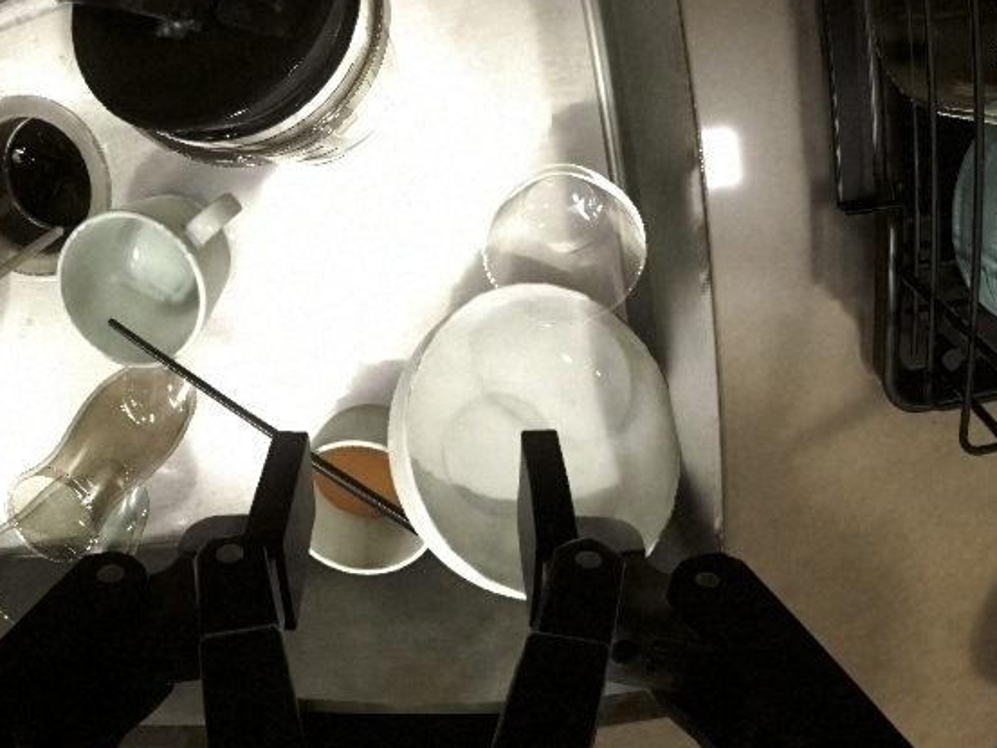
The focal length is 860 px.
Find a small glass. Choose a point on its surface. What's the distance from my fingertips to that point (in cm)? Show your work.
Where the fingertips would meet: pixel (416, 465), depth ≈ 17.8 cm
Small glass: pixel (583, 237), depth ≈ 45.6 cm
Ahead = object depth - fingertip depth = 45.6 - 17.8 = 27.8 cm
Right of the fingertips ≈ 8.2 cm
Down from the fingertips ≈ -8.8 cm
Distance = √(ahead² + right² + down²) = √(27.8² + 8.2² + (-8.8)²) = 30.3 cm
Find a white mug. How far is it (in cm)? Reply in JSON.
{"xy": [155, 271], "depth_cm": 42.7}
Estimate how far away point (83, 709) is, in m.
0.13
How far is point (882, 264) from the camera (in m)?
0.27
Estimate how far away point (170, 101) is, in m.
0.24
